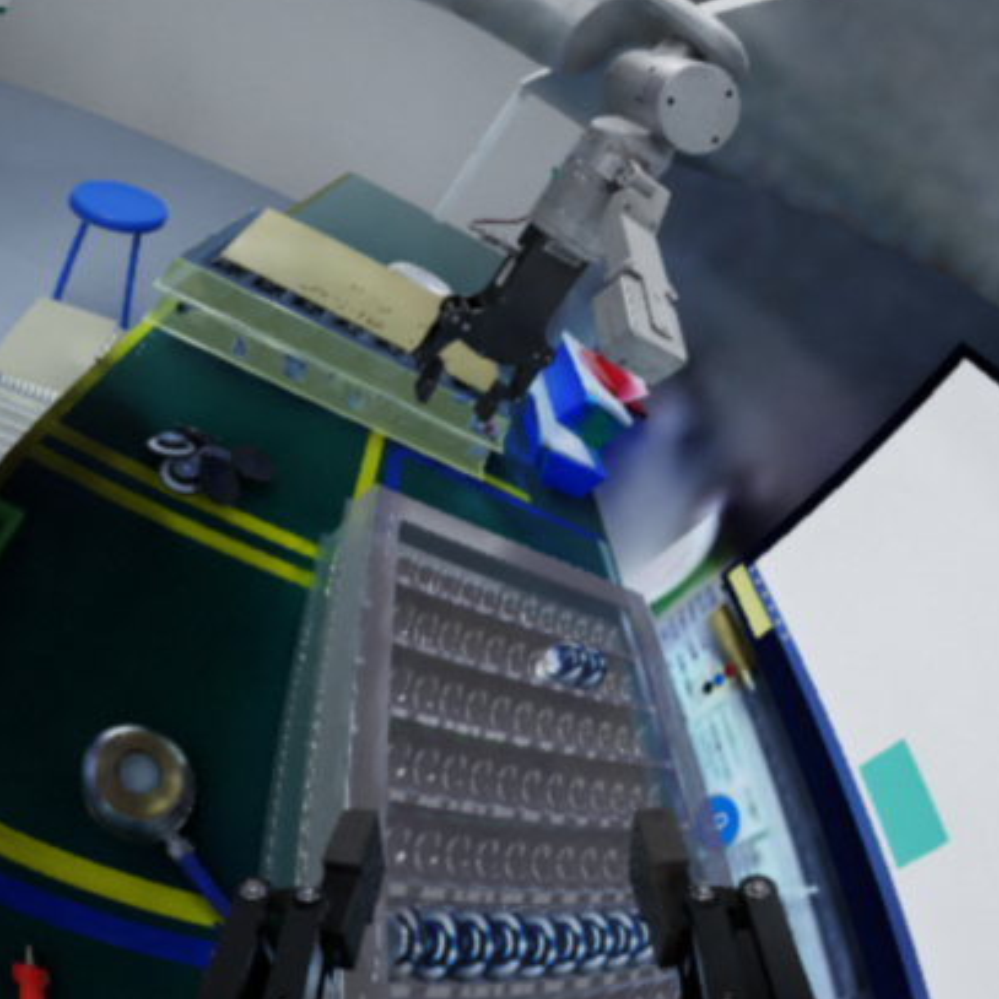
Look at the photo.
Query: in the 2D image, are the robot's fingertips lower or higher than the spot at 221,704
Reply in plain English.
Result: In the 2D image, the robot's fingertips appear lower than the spot at 221,704.
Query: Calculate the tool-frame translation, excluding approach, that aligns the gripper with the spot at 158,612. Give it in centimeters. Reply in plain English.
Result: Shift 21.4 cm left and 2.2 cm down.
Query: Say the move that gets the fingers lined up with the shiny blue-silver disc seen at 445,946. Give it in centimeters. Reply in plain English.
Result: Shift 2.6 cm left and 13.0 cm down.
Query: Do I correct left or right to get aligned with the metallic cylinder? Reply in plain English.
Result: Confirmed: left.
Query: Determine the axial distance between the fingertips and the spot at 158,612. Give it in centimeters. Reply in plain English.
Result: 20.1 cm along the approach axis.
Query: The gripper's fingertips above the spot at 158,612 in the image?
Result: No.
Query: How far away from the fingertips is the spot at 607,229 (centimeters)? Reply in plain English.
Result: Approximately 29.7 cm.
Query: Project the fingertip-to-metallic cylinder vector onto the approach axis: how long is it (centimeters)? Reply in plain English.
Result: Around 8.6 cm forward.
